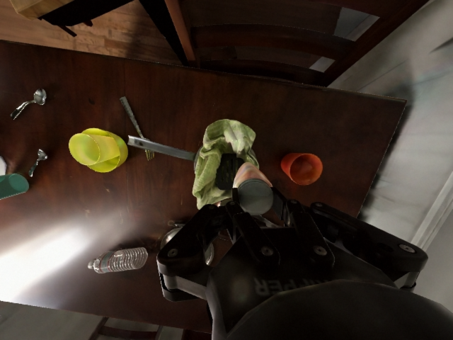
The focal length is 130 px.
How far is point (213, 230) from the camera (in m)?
0.113
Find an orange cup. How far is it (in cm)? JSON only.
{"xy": [307, 173], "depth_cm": 35.9}
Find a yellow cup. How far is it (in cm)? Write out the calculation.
Pixel: (100, 145)
Edge pixels: (94, 134), (94, 164)
Apparent size = 164 - 134 = 30 px
Real size ~ 7.8 cm
Depth = focal length * real size / apparent size = 130 * 7.8 / 30 = 33.8 cm
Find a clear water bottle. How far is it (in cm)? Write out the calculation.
Pixel: (111, 263)
Edge pixels: (119, 250), (121, 270)
Apparent size = sqrt((121 - 119)**2 + (270 - 250)**2) = 20 px
Real size ~ 6.5 cm
Depth = focal length * real size / apparent size = 130 * 6.5 / 20 = 42.2 cm
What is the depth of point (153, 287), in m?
0.539
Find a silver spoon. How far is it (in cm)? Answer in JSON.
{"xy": [42, 95], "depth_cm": 38.0}
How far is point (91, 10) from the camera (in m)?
0.378
